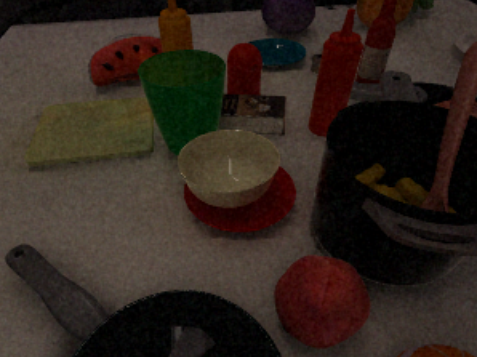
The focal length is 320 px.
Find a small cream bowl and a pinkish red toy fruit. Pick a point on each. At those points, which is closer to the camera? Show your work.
Small cream bowl: at (236, 168), depth ≈ 29.0 cm
Pinkish red toy fruit: at (324, 316), depth ≈ 16.4 cm
Compare the depths: 16.4 < 29.0
Closer to the camera: pinkish red toy fruit
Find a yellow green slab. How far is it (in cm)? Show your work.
Position in the image: (74, 141)
Edges: (32, 136), (153, 124)
Size in pixels = √((153 − 32)² + (136 − 124)²) = 122 px
Actual size ≈ 12.6 cm
Distance from the camera = focal length × actual size / size in pixels = 320 × 12.6 / 122 = 33.0 cm
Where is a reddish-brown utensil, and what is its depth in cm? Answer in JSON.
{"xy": [464, 90], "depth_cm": 21.0}
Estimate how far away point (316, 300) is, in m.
0.164
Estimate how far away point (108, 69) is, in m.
0.402
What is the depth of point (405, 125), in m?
0.243
